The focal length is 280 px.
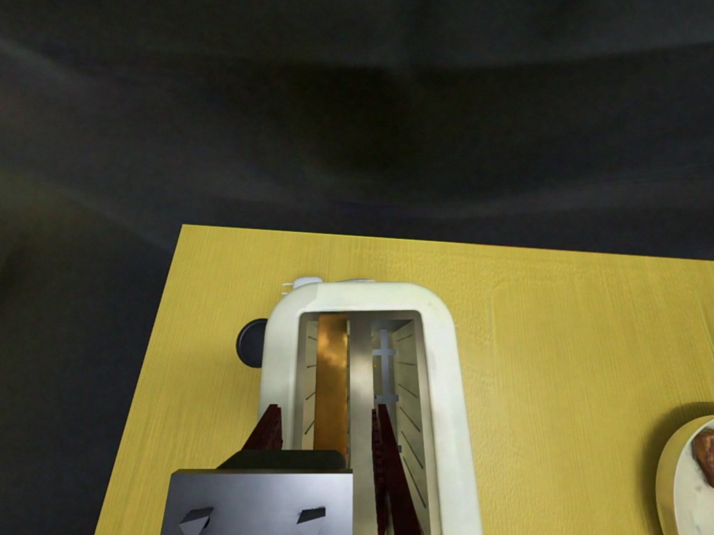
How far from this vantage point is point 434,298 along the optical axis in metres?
0.185

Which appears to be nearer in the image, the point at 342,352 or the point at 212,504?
the point at 212,504

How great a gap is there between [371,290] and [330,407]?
75 millimetres

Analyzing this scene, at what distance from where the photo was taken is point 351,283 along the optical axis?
191 millimetres

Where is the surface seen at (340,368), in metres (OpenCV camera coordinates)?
(-0.009, 0.054, 0.148)

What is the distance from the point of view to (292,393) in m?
0.166

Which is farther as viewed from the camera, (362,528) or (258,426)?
(362,528)

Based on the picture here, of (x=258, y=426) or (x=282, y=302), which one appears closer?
(x=258, y=426)

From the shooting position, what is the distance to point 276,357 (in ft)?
0.567

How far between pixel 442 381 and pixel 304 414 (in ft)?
0.285

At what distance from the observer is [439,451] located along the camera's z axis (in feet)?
0.513

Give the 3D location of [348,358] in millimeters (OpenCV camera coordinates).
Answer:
(-9, 97, 294)

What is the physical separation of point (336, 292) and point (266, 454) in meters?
0.134

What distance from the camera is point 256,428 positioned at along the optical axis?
0.116 metres

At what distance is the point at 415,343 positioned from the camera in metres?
0.178

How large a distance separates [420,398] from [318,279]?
0.210 metres

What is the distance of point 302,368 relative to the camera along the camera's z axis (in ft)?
0.569
